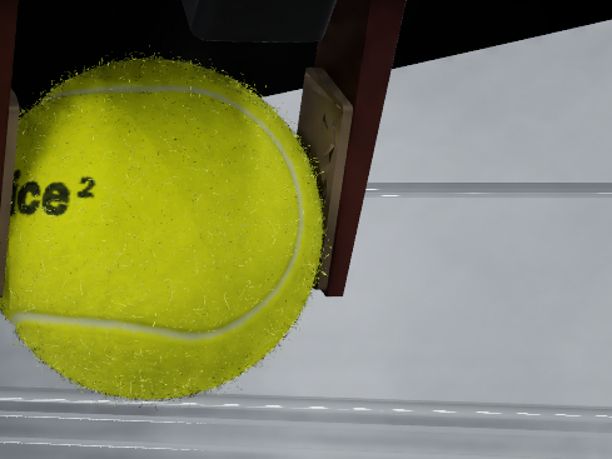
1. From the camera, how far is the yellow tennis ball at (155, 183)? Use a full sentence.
The estimated depth of the yellow tennis ball at (155, 183) from the camera is 17.0 inches.
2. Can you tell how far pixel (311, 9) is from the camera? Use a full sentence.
The depth of pixel (311, 9) is 15.7 inches.
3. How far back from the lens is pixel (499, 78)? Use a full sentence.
The distance from the camera to pixel (499, 78) is 27.6 inches.
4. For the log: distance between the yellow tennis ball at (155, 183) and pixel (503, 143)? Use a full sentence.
In the real scene, the yellow tennis ball at (155, 183) and pixel (503, 143) are separated by 10.2 inches, point to point.
